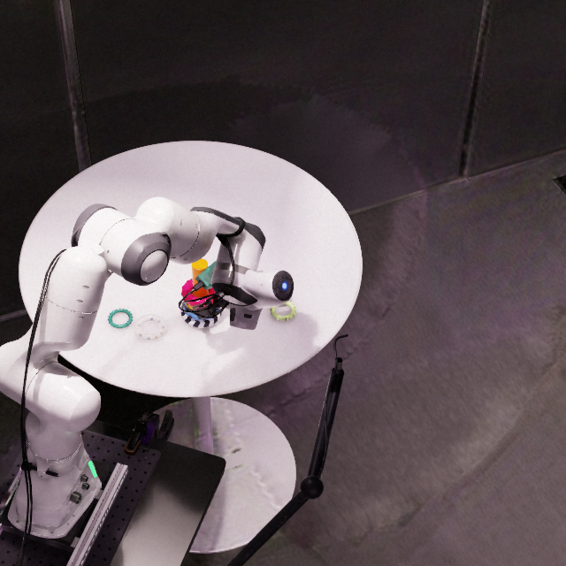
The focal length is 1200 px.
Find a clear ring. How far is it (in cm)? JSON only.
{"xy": [137, 330], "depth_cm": 298.7}
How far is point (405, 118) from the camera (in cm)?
452.2
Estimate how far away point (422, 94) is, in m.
4.465
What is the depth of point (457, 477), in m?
4.012
